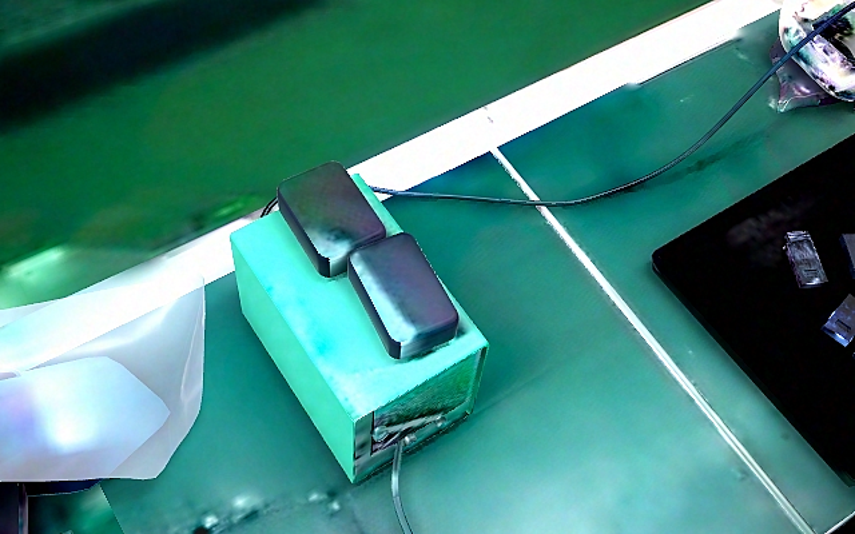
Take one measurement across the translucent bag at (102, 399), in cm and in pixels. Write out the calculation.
True size ≈ 10.1 cm
Edge pixels: (102, 290), (102, 480)
Size in pixels = 480 - 290 = 190 px
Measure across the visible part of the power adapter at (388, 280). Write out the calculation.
True size ≈ 12.4 cm
Edge pixels: (296, 174), (442, 342)
Size in pixels = √((442 - 296)² + (342 - 174)²) = 223 px
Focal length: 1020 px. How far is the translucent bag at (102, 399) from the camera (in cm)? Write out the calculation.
Distance = focal length · true size / size in pixels = 1020 · 10.1 / 190 = 54.2 cm
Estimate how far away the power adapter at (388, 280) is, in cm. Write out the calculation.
Distance = focal length · true size / size in pixels = 1020 · 12.4 / 223 = 56.7 cm
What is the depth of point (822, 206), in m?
0.72
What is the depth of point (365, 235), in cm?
54.2
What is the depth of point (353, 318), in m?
0.54
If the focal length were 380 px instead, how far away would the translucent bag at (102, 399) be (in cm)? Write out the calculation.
Distance = focal length · true size / size in pixels = 380 · 10.1 / 190 = 20.2 cm
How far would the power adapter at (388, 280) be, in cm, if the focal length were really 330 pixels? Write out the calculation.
Distance = focal length · true size / size in pixels = 330 · 12.4 / 223 = 18.3 cm
